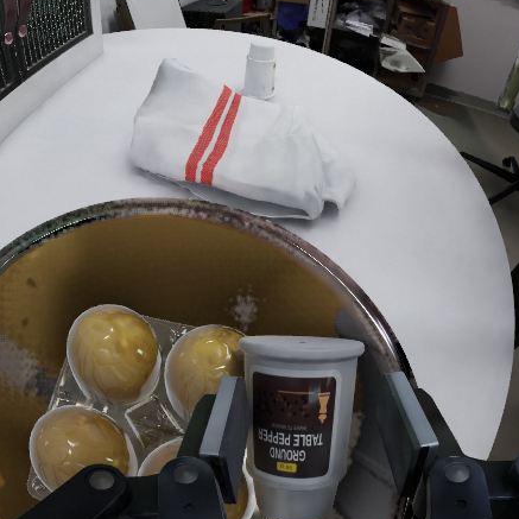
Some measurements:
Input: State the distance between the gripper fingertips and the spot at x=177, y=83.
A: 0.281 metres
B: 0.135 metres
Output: A
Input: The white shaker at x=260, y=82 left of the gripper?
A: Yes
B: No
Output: A
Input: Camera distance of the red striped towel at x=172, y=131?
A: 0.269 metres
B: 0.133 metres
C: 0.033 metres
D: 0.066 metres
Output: A
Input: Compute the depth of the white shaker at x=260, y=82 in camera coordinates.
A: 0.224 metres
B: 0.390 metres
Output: B
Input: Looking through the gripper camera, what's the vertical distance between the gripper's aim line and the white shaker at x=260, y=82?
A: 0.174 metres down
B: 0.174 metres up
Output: B
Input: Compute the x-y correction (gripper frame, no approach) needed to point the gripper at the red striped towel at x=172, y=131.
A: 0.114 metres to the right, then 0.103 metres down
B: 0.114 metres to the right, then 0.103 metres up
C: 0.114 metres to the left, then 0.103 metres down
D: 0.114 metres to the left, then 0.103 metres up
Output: D
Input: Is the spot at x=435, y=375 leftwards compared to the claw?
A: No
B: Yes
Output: A
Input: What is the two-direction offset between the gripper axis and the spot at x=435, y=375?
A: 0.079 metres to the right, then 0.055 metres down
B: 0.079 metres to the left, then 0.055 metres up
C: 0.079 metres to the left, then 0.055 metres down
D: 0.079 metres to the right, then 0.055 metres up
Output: A
